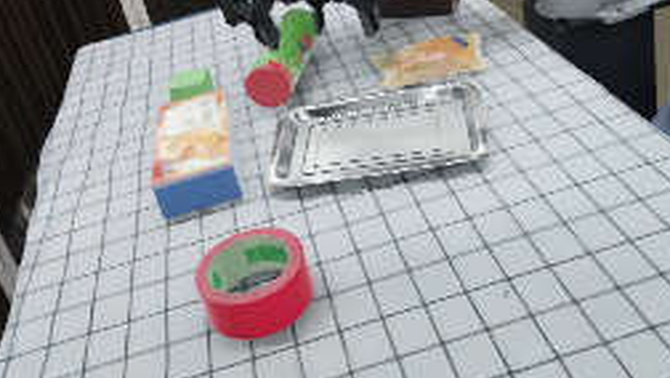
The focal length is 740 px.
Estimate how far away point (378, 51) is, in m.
1.131
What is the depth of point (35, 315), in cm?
75.6
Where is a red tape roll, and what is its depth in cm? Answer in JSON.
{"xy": [261, 248], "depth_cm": 72.1}
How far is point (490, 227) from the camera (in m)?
0.716
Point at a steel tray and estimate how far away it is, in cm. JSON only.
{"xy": [320, 147], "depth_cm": 91.1}
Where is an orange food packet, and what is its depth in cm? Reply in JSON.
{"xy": [440, 59], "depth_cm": 100.6}
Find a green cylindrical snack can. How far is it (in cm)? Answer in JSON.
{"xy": [272, 67], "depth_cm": 100.9}
